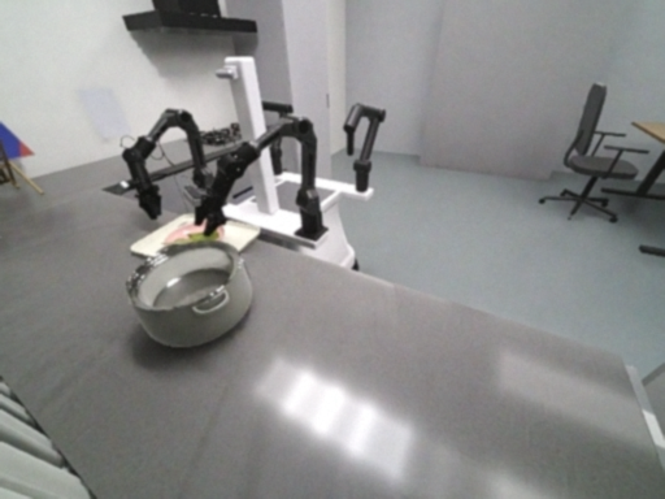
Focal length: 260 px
Find the distance between the electric pot @ column 164, row 289 and the camera. Report lengths in inches. Roughly is fine. Format: JSON
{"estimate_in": 26}
Checking: how far is the dish rack @ column 5, row 177 from my camera right now? Report lengths in inches. Roughly is fine. Format: JSON
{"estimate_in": 55}
How far from the camera would you say point column 322, row 332 is? Report lengths in inches. Roughly is fine. Format: JSON
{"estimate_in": 24}
